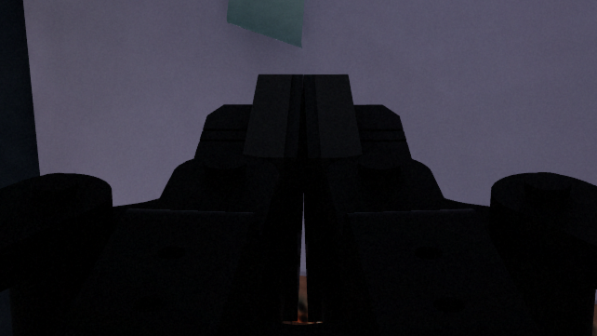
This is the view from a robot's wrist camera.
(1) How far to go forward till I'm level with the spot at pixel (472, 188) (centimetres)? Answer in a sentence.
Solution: The along-axis distance from the fingertips to the spot at pixel (472, 188) works out to 10.5 centimetres.
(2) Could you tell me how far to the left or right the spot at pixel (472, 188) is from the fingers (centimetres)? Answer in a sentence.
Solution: In the left-right direction, the spot at pixel (472, 188) is displaced from the claw by 4.2 centimetres right.
